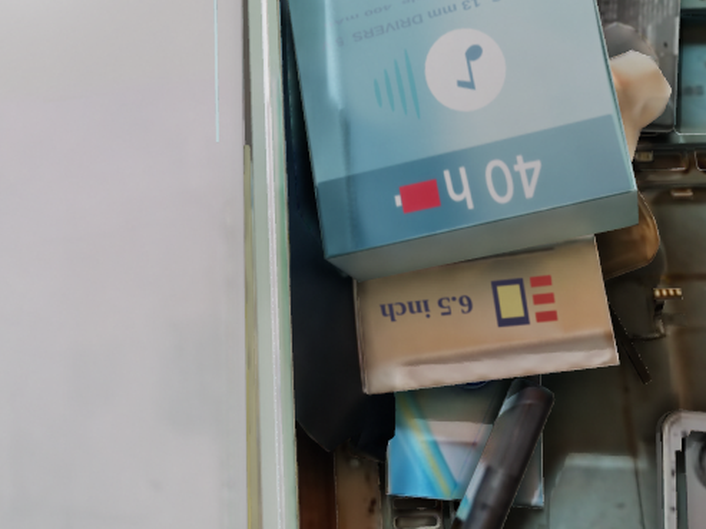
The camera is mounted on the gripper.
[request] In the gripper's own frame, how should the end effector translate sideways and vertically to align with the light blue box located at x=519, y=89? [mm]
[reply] 69 millimeters right, 82 millimeters down
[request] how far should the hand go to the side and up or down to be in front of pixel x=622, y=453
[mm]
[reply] 115 millimeters right, 211 millimeters down
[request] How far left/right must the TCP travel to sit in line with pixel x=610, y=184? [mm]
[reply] 91 millimeters right
